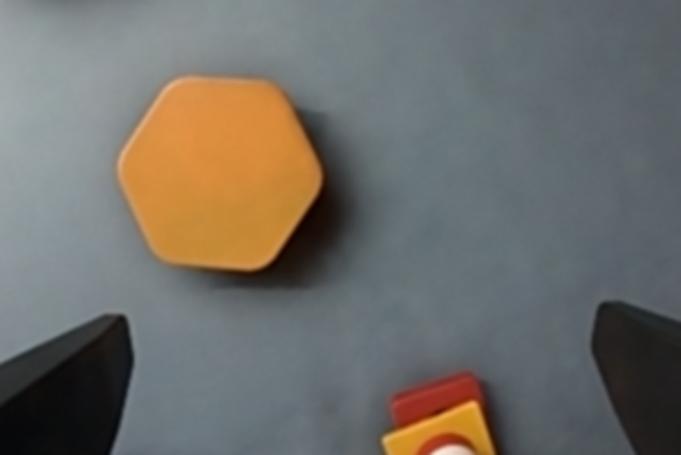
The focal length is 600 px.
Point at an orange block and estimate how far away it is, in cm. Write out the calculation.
Position in the image: (191, 202)
Endpoints: (118, 168), (322, 178)
Size in pixels = √((322 - 118)² + (178 - 168)²) = 204 px
Actual size ≈ 5.1 cm
Distance from the camera = focal length · actual size / size in pixels = 600 · 5.1 / 204 = 15.0 cm
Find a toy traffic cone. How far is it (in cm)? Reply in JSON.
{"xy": [433, 447], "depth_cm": 15.4}
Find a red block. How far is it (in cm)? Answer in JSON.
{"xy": [444, 391], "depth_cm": 16.0}
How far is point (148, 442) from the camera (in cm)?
16.8
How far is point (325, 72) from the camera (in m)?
0.159
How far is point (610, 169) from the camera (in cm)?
16.1
